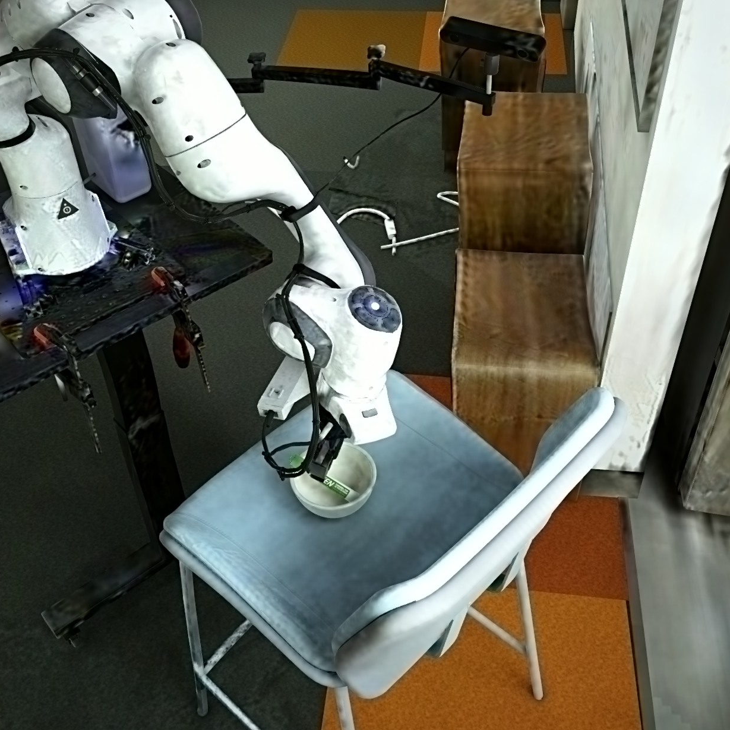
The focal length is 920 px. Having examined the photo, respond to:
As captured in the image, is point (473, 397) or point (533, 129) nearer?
point (473, 397)

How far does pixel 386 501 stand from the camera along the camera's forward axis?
1420 mm

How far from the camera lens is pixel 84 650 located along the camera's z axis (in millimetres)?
1918

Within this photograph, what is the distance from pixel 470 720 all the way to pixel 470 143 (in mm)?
1427

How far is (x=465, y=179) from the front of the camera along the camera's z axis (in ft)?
7.589

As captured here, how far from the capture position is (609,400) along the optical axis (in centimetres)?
115.9

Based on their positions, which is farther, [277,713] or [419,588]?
[277,713]

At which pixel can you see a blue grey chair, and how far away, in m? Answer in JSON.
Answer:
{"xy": [447, 501], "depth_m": 1.414}

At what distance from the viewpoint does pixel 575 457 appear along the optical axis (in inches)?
42.95

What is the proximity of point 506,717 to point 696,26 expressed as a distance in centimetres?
128.7

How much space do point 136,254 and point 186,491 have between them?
820 mm

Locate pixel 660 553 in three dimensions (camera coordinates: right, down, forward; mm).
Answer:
(662, 421, 2055)

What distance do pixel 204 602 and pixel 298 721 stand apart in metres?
0.347

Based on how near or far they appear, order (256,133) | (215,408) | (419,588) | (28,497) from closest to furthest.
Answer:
(419,588), (256,133), (28,497), (215,408)

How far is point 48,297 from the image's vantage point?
1.499 meters

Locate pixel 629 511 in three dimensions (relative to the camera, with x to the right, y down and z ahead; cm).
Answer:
(61.8, 34.1, 214.2)

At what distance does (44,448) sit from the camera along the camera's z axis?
2.332 meters

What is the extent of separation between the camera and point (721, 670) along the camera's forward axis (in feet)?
6.064
